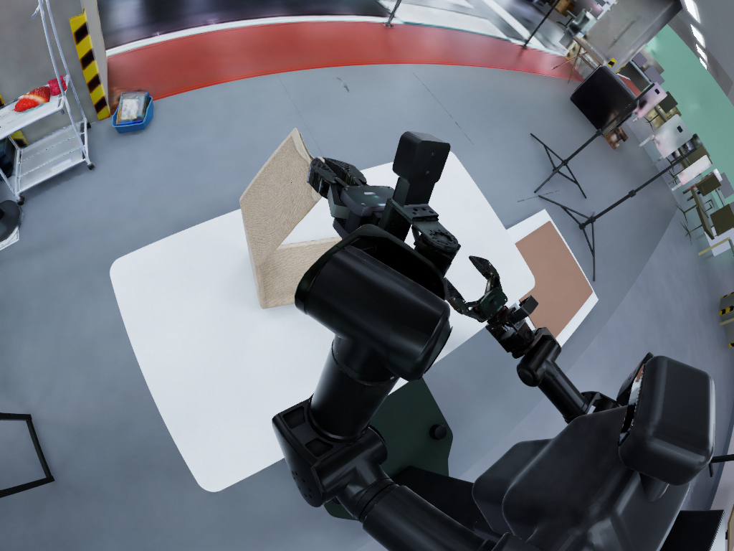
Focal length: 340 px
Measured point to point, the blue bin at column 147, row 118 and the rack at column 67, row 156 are 0.6 m apart.
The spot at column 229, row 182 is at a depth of 1.7 m.
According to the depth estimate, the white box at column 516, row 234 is 2.2 m from the camera.
